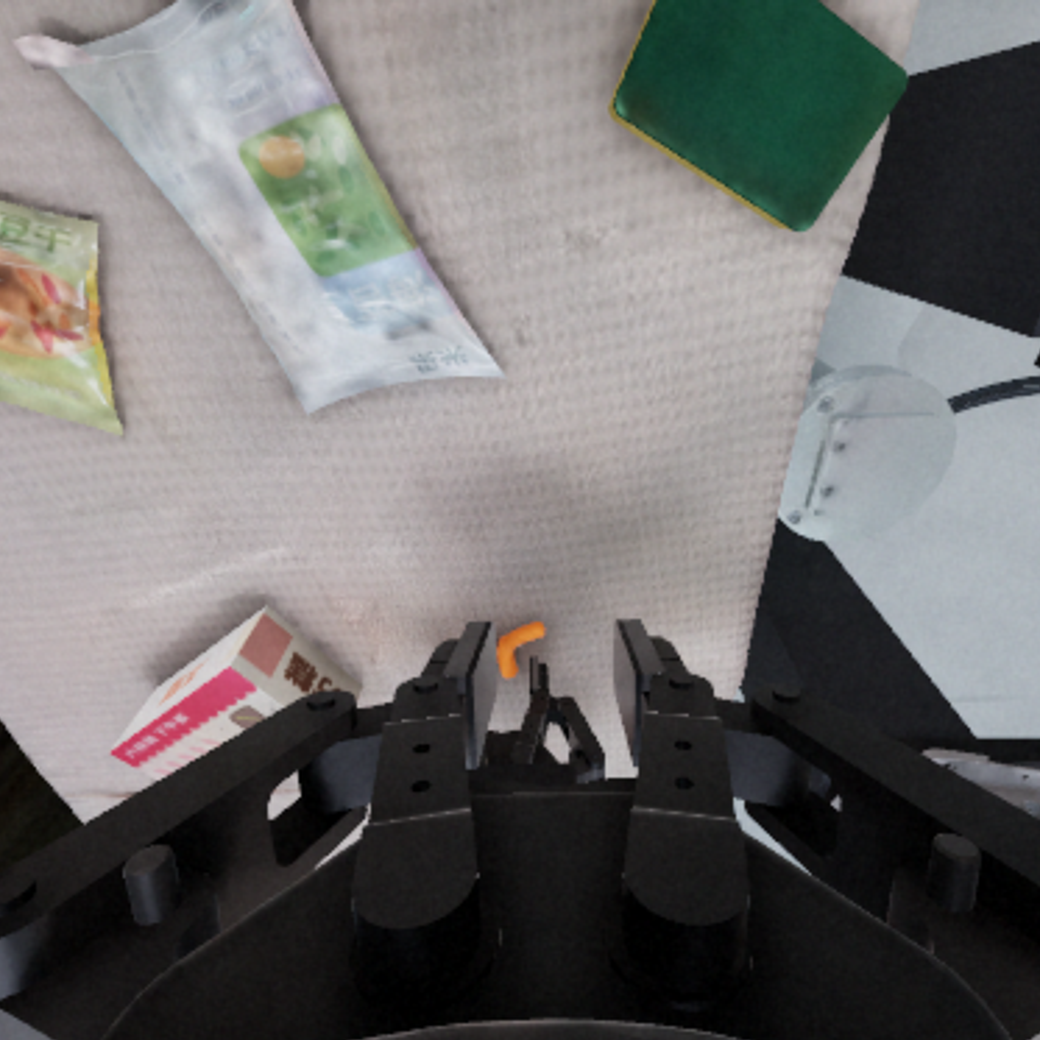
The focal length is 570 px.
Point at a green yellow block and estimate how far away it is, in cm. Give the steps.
Pixel: (809, 90)
Endpoints: (647, 16), (861, 155)
Size in pixels = sqrt((861 - 647)**2 + (155 - 16)**2) = 255 px
Real size ~ 10.7 cm
Depth = focal length * real size / size in pixels = 570 * 10.7 / 255 = 23.9 cm
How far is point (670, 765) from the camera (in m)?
0.078
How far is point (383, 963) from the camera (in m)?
0.052
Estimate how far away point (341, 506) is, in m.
0.372
